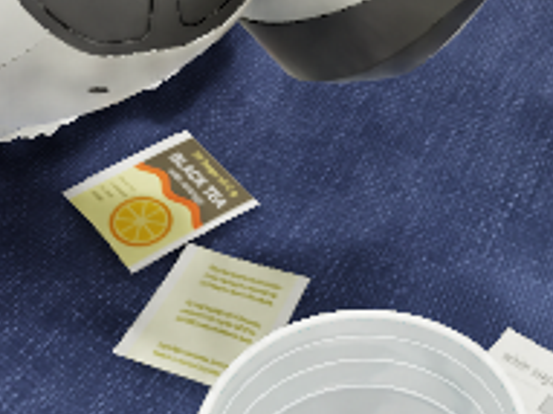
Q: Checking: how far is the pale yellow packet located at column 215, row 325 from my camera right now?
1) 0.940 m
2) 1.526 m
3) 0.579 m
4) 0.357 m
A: 3
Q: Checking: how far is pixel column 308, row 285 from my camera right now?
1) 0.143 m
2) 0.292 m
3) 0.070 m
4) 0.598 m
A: 4
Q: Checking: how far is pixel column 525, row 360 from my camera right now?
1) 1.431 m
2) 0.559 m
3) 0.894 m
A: 2
